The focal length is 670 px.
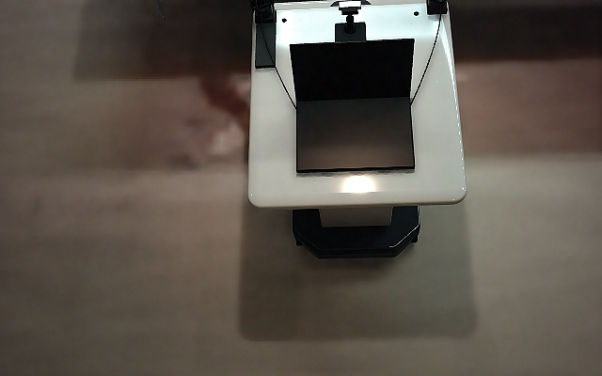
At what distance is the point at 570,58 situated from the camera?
3.08 m

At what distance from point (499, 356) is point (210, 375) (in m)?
1.15

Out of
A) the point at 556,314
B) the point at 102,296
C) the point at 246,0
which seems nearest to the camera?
the point at 556,314

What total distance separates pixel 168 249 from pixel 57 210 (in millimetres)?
559

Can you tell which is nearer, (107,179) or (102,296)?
(102,296)

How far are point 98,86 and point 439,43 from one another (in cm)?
172.9

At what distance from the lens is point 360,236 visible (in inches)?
106.38

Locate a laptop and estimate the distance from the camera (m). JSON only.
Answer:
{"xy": [330, 78], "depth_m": 2.150}

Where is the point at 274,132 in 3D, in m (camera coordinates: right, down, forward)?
(-0.089, -0.186, 2.228)

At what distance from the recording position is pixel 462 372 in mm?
2602

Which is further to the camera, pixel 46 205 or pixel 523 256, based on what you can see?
pixel 46 205

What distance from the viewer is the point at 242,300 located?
2780 millimetres

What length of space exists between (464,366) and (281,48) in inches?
55.30

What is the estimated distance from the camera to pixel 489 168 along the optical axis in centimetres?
291.1

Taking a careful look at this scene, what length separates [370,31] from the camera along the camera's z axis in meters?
2.35

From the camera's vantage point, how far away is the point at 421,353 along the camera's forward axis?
264.1 cm

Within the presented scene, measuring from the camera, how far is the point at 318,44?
2.04 meters

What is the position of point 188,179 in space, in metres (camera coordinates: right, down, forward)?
(-0.506, -0.040, 3.009)
